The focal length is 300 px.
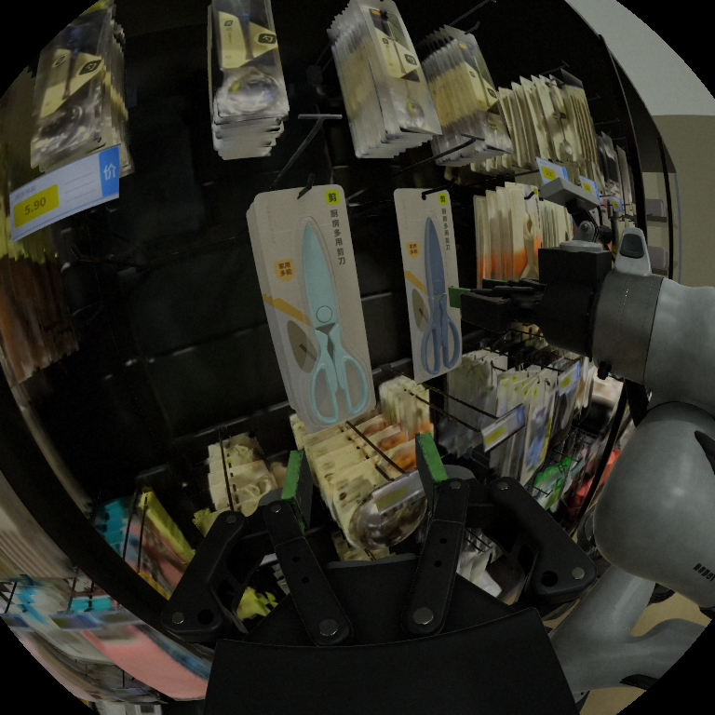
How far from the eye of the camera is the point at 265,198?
0.832ft

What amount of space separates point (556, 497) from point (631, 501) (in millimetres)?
1031

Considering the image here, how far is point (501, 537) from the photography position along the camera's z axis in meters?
0.10

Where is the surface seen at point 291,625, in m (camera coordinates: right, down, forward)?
(-0.019, 0.078, 0.063)

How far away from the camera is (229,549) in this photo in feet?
0.30

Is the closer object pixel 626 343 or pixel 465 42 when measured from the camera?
pixel 626 343

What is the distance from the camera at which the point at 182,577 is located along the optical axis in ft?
0.24

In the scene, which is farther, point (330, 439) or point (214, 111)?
point (330, 439)

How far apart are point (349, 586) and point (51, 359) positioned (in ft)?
1.47

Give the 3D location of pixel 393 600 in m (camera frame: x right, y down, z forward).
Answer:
(0.011, 0.072, 0.069)

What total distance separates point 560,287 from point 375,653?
26.7 centimetres

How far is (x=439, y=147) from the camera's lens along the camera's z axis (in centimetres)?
43.1

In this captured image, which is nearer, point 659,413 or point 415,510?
point 659,413

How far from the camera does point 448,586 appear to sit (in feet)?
0.22

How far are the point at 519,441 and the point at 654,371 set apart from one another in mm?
505

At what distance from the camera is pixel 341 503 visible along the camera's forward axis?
41.8 cm

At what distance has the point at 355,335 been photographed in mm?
339
